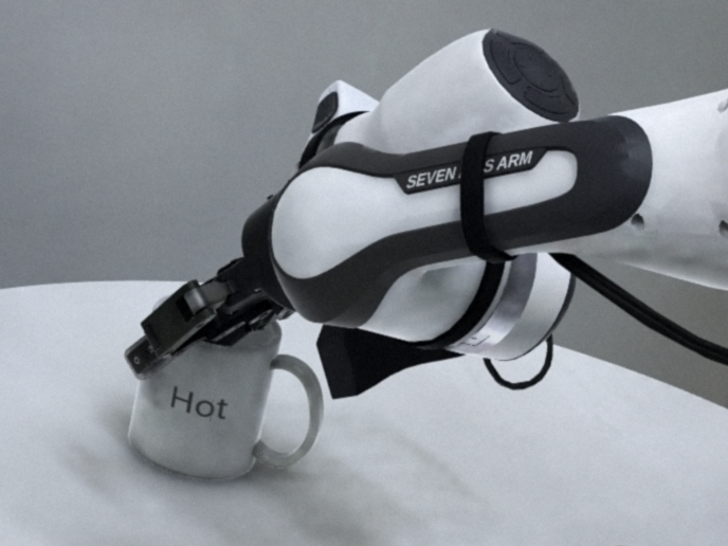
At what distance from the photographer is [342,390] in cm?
181.7

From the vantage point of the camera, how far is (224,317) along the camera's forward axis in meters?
1.91

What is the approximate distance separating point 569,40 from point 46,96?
1.808 ft

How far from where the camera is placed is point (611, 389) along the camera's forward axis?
224.9cm

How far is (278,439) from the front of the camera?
6.783 feet

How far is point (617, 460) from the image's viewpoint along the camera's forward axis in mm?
2145

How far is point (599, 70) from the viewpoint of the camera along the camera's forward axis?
2829mm

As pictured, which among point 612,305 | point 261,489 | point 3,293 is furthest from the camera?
point 612,305

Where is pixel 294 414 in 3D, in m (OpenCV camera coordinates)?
(-0.047, 0.095, 2.107)

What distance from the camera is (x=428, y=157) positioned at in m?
1.64

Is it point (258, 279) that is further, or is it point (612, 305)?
point (612, 305)

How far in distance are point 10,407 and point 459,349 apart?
40.2cm

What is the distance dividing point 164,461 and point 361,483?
13.4cm

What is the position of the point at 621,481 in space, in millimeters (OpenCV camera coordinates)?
(175, 142, 2117)

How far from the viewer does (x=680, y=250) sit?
5.141 feet

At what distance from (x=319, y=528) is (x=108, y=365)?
0.23m

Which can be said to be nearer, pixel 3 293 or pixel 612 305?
pixel 3 293

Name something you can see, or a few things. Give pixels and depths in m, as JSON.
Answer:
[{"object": "white mug", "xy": [224, 419], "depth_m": 1.977}]
